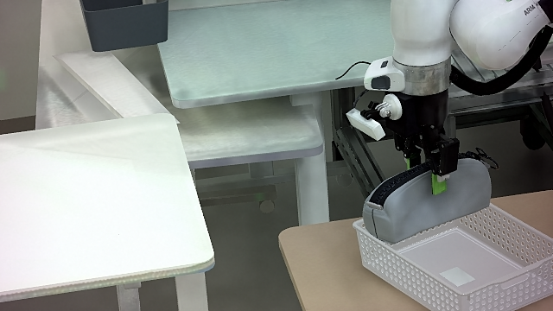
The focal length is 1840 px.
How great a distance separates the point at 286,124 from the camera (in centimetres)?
388.8

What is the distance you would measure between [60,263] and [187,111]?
1029 millimetres

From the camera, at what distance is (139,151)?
3.358m

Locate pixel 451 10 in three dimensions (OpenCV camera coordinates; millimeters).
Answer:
(261, -216, 2736)

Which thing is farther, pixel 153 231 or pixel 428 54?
pixel 153 231

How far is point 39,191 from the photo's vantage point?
10.633ft

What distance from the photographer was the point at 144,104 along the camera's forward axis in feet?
12.583

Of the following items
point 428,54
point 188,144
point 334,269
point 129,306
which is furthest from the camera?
point 188,144

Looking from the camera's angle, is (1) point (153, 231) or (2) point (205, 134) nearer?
(1) point (153, 231)

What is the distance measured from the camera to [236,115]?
12.953 feet

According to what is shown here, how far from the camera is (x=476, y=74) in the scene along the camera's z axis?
3.939 metres

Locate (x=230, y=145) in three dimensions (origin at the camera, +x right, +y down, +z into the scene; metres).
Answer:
(-0.096, -0.021, 3.816)

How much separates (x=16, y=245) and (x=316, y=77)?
38.87 inches

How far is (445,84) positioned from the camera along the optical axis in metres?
2.771

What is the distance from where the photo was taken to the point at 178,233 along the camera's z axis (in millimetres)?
3063

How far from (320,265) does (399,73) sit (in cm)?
37.0

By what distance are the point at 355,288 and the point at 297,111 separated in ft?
3.648
